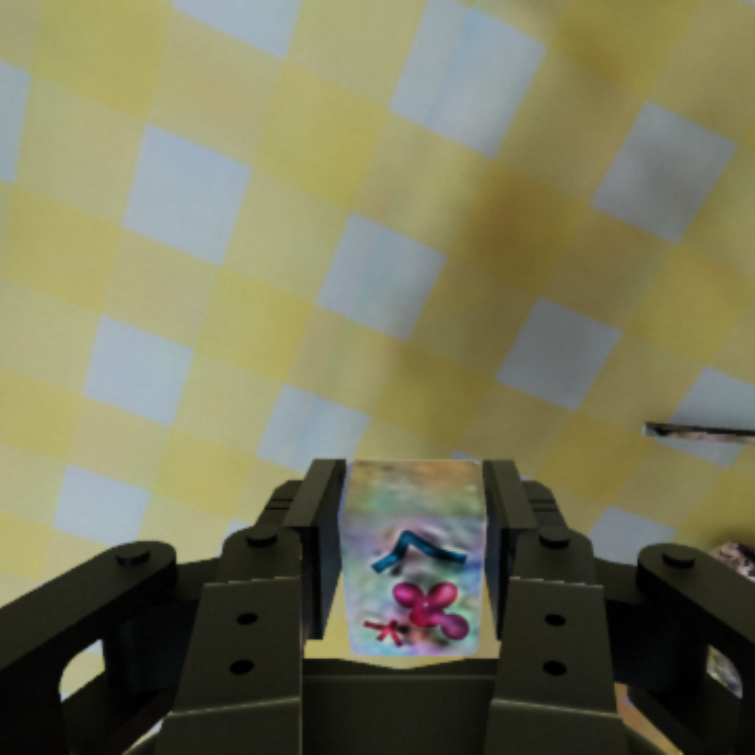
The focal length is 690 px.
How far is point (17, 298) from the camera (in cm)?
18.9
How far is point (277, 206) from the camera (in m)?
0.177
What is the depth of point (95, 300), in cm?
18.9
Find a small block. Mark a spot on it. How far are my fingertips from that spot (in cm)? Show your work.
Where the fingertips would meet: pixel (413, 511), depth ≈ 15.1 cm
Small block: pixel (395, 584), depth ≈ 14.8 cm
Ahead = object depth − fingertip depth = 14.8 − 15.1 = -0.3 cm
Right of the fingertips ≈ -0.4 cm
Down from the fingertips ≈ 1.5 cm
Total distance = √(ahead² + right² + down²) = √((-0.3)² + (-0.4)² + 1.5²) = 1.6 cm
